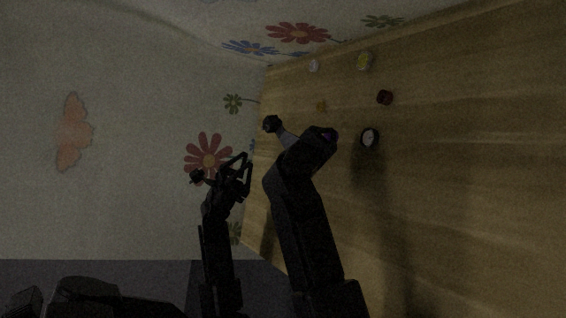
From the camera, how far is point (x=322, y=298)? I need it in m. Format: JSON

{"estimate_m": 0.527}

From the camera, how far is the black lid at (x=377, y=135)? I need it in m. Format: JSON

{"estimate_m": 0.749}

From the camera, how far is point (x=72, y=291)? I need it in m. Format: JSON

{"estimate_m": 0.773}

